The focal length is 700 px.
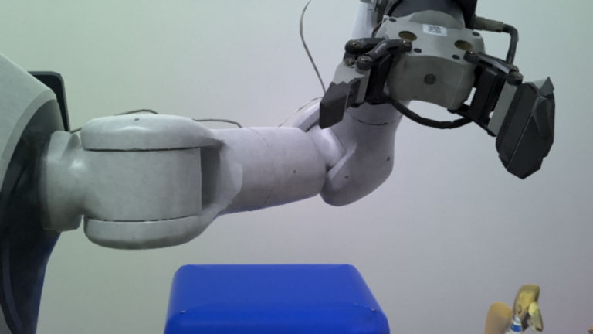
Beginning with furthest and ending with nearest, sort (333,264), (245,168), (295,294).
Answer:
(333,264)
(295,294)
(245,168)

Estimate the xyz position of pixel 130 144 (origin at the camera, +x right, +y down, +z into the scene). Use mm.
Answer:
(-147, -19, 621)

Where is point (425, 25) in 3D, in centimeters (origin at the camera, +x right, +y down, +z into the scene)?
(9.1, -10.0, 49.5)

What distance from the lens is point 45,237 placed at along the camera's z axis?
64.6cm

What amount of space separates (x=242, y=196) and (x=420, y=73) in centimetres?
30.2

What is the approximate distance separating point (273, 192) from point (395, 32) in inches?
12.32

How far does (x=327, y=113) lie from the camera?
1.405ft

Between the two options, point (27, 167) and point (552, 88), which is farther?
point (27, 167)

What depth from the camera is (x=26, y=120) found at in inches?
24.42

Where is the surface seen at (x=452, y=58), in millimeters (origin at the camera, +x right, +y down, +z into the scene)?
(104, -72, 468)

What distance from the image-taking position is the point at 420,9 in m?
0.50

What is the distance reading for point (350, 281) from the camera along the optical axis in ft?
4.94

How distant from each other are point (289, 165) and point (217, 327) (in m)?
0.63

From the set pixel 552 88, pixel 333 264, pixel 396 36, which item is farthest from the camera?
pixel 333 264

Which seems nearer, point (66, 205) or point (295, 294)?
point (66, 205)

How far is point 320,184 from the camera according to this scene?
0.82 m

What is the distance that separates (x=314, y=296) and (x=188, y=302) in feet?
0.83

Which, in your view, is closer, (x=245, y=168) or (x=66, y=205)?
(x=66, y=205)

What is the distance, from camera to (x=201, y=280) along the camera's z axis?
4.856ft

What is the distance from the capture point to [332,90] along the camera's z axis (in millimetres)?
435

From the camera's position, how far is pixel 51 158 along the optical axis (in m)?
0.63

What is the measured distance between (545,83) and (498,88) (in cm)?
3.8

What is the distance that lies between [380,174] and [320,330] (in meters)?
0.56
